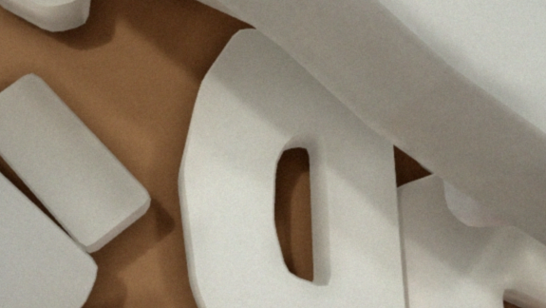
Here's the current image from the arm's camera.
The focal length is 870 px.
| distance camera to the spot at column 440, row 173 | 10.3 cm |
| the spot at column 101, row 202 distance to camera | 13.6 cm |
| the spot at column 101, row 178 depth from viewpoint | 13.6 cm |
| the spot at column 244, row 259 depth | 13.8 cm |
